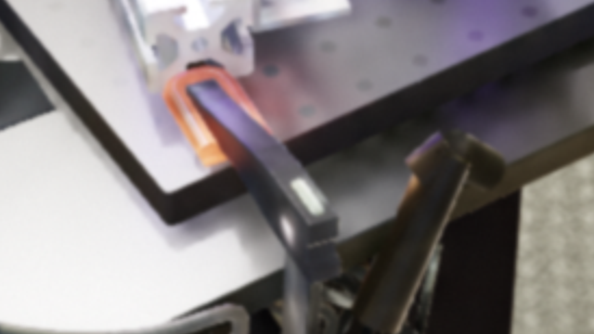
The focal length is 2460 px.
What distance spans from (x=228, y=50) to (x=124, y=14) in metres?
0.05

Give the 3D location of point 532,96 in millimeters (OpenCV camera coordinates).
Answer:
(90, -27, 943)

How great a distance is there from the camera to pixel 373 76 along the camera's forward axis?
92.6 cm

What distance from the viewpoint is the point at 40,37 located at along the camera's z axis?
943mm

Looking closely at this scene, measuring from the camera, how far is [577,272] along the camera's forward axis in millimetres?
1879

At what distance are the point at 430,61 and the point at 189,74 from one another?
0.09 meters

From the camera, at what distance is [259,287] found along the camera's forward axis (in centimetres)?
88.0

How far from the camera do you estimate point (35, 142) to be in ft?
3.05

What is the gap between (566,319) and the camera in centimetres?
184.5

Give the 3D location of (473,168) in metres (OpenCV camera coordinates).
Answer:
(0.064, 0.000, 0.895)

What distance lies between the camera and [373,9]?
3.124 feet

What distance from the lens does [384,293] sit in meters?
0.90

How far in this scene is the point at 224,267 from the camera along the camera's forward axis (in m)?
0.88

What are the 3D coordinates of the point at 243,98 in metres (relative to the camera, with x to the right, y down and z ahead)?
(-0.020, -0.025, 0.909)
